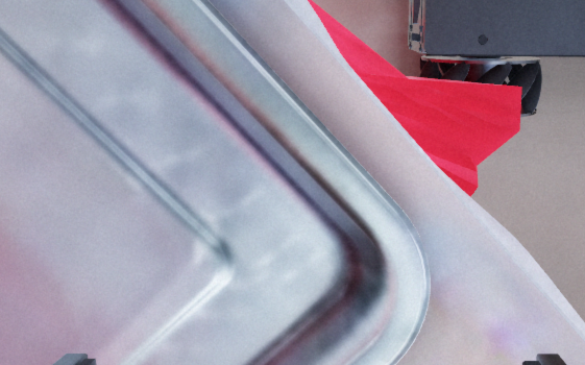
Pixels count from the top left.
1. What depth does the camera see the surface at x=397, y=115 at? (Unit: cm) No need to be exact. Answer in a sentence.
From the look of it, the surface at x=397, y=115 is 55 cm from the camera.
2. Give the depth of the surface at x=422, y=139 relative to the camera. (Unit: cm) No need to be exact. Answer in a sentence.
In camera coordinates, the surface at x=422, y=139 has a depth of 50 cm.
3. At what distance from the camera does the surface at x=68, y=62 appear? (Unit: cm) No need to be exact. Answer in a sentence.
The surface at x=68, y=62 lies at roughly 17 cm from the camera.
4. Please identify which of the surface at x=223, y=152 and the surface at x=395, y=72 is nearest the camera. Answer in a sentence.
Between the surface at x=223, y=152 and the surface at x=395, y=72, the lens is nearest to the surface at x=223, y=152.
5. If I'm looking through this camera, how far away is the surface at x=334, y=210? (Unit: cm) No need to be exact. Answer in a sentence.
Along the camera's viewing axis, the surface at x=334, y=210 is 17 cm out.
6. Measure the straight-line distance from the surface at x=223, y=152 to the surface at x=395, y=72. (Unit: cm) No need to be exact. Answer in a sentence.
The vector from the surface at x=223, y=152 to the surface at x=395, y=72 has a length of 27 cm.
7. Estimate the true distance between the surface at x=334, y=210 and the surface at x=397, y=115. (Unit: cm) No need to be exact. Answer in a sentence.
The real-world distance between the surface at x=334, y=210 and the surface at x=397, y=115 is approximately 40 cm.
